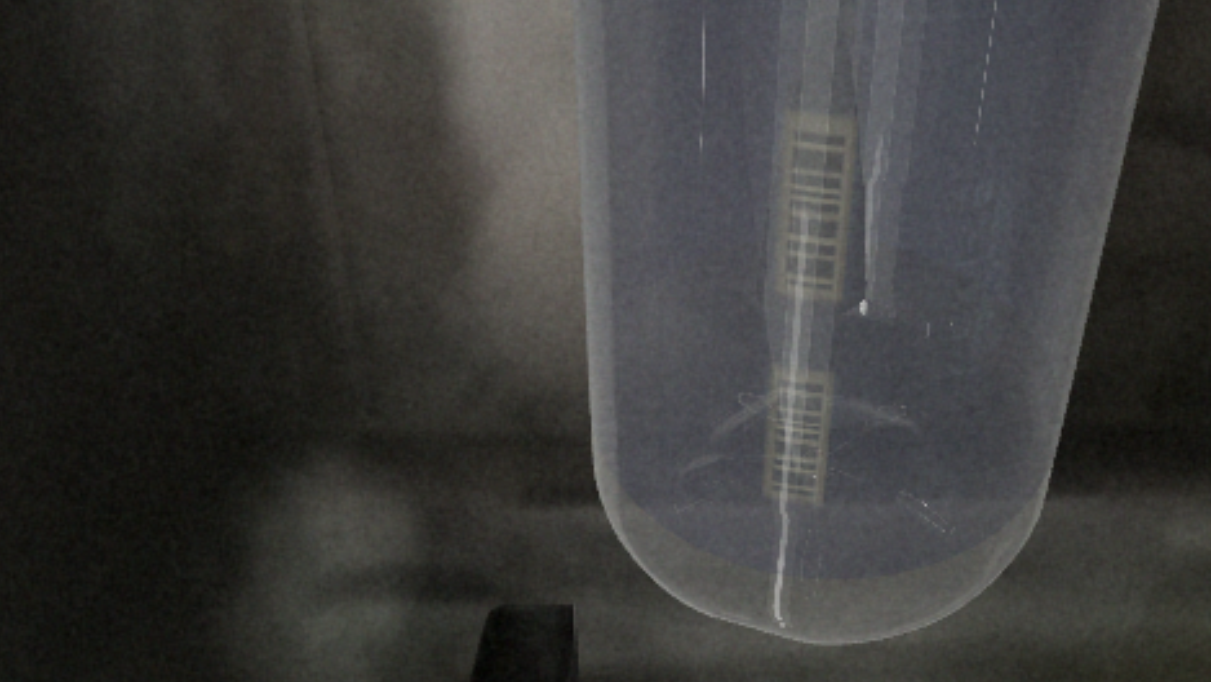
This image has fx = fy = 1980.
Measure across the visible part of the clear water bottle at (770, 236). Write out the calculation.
Actual size ≈ 6.8 cm
Endpoints: (580, 236), (1105, 236)
Apparent size = 1105 - 580 = 525 px
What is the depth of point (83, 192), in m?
0.29
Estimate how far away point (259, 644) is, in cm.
36.4
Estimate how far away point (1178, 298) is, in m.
0.34
